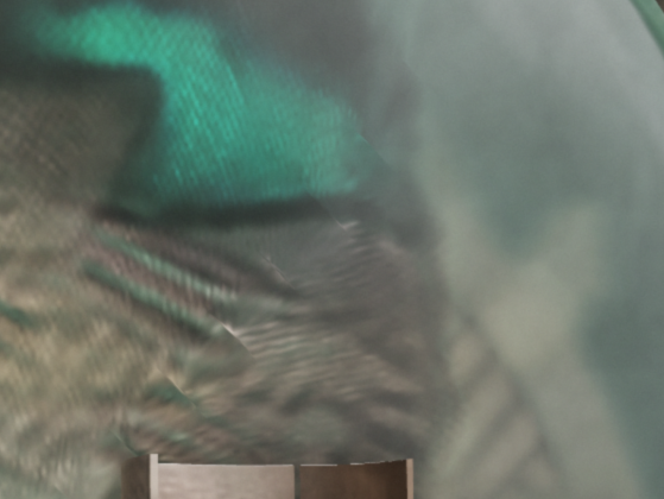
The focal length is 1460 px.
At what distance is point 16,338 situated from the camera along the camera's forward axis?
0.171m

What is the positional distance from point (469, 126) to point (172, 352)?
0.146ft

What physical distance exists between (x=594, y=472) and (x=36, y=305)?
0.224 feet

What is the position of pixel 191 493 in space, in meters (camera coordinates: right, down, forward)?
(-0.016, 0.027, 0.164)

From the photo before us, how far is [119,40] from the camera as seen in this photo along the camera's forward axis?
17.4 cm

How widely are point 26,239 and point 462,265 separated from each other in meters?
0.052

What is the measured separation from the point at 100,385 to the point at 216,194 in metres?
0.027

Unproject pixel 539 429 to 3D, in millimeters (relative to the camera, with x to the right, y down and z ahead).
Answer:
(24, 21, 172)

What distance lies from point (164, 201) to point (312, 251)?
0.019 meters

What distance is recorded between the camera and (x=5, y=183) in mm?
173

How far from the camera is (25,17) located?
0.174 meters

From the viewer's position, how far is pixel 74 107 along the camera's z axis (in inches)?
6.84

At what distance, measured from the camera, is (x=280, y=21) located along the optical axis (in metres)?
0.175

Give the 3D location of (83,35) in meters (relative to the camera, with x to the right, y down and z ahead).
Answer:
(-0.030, -0.026, 0.174)

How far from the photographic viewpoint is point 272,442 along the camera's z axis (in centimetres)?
17.1

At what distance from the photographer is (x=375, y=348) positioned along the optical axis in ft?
0.566

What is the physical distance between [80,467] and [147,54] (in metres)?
0.050

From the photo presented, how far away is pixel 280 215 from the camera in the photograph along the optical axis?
173 mm
